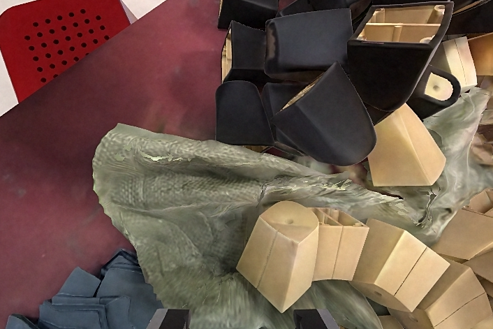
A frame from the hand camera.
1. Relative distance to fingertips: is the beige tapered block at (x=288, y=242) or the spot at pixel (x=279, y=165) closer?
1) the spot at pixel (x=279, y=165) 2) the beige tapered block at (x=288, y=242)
2)
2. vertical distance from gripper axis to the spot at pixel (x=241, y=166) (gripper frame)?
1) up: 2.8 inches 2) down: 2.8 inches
1)
